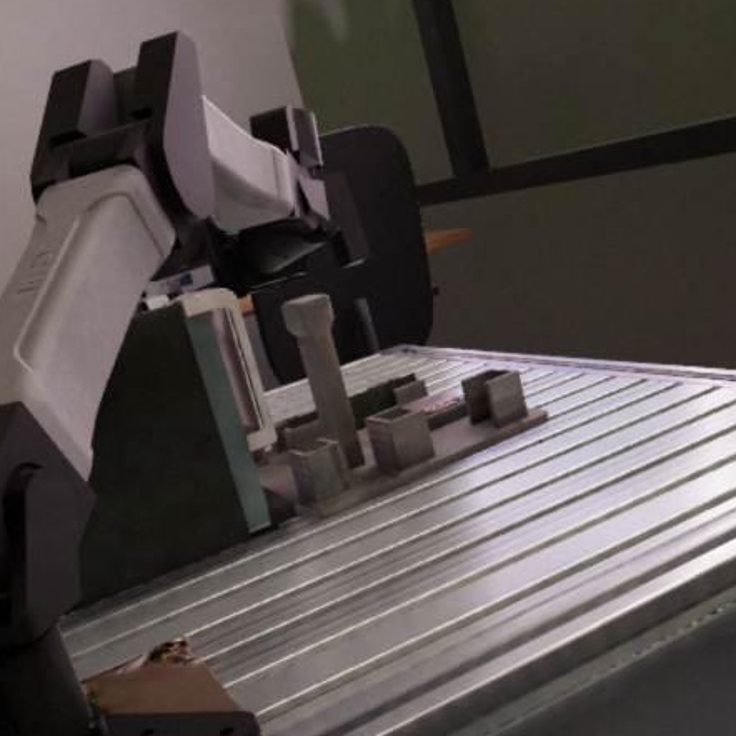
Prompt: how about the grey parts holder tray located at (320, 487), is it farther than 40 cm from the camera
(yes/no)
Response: Yes.

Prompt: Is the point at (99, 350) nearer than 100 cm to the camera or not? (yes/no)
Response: Yes.

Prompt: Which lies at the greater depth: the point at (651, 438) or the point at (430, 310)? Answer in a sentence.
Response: Of the point at (651, 438) and the point at (430, 310), the more distant from the viewpoint is the point at (430, 310).

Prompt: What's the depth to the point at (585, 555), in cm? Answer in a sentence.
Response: By my estimate, the point at (585, 555) is 52.2 cm from the camera.

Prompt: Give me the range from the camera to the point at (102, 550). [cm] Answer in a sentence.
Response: The point at (102, 550) lies at roughly 62.9 cm from the camera.

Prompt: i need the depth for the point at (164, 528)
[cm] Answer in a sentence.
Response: From the viewpoint of this photo, the point at (164, 528) is 64.7 cm away.

